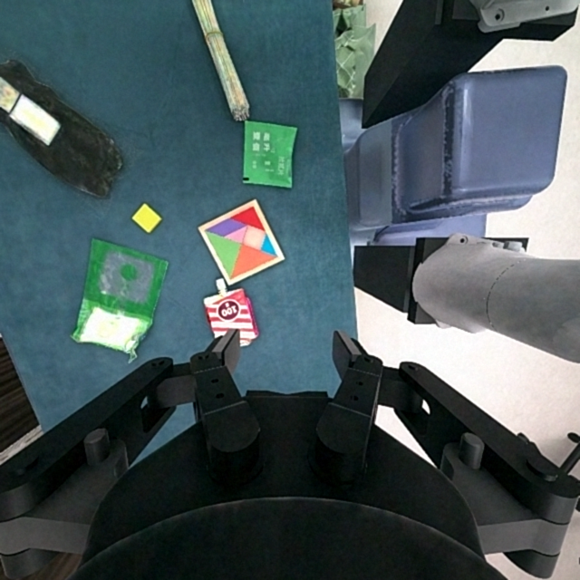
Which of these two is further from the camera: point (4, 269), the black bag at (62, 155)?
A. point (4, 269) B. the black bag at (62, 155)
Answer: A. point (4, 269)
From where this photo was taken, how far away is the red striped pouch at (229, 311)?
A. 16.2 inches B. 10.2 inches
Answer: A. 16.2 inches
Work out how far the wooden tangram board at (256, 236) is from the camera's viewpoint.
A. 30.6 inches B. 16.2 inches C. 8.6 inches
Answer: B. 16.2 inches
